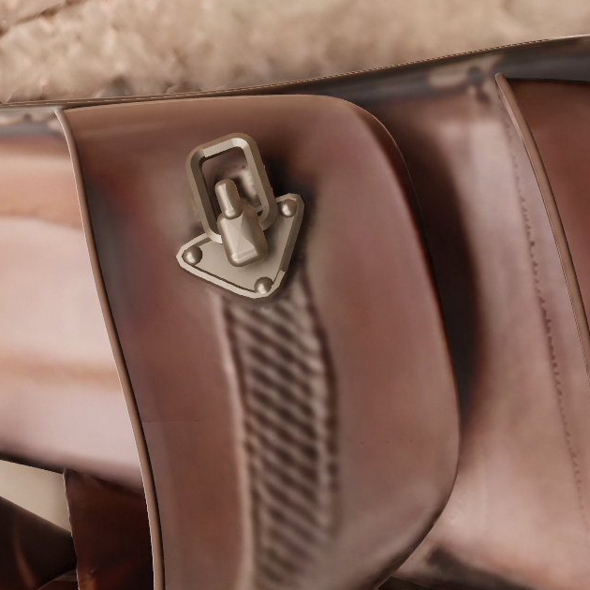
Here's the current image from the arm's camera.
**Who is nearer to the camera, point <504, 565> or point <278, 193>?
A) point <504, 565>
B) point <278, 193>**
B

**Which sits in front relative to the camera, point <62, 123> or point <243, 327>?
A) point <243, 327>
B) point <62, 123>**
A

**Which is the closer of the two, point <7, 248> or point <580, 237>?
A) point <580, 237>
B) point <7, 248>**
A

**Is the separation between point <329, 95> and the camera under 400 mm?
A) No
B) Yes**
B

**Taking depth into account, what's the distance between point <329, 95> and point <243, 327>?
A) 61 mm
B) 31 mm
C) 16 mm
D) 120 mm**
A

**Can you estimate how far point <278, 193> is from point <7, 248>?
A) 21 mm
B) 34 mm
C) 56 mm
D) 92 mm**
D

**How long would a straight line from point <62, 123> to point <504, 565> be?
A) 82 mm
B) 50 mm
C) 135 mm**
C

